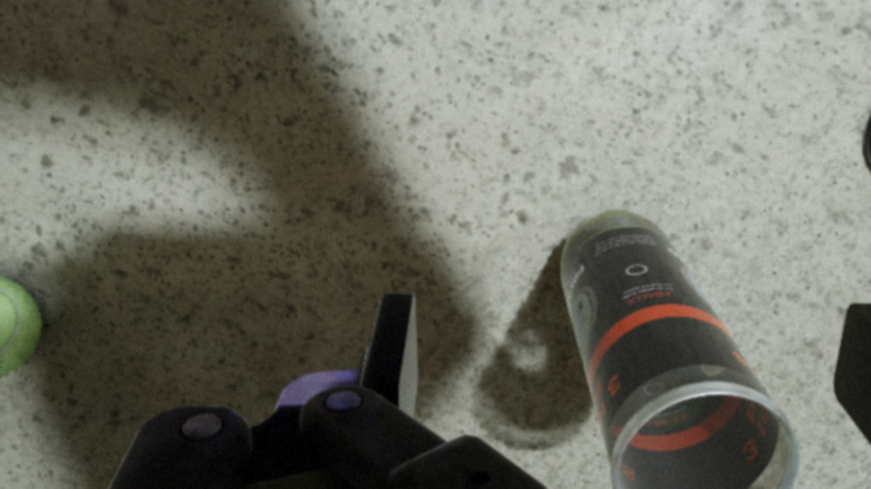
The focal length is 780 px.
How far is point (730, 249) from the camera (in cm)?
51.8
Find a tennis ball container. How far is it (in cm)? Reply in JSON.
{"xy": [663, 355], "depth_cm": 33.0}
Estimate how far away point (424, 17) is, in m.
0.456
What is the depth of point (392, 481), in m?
0.092
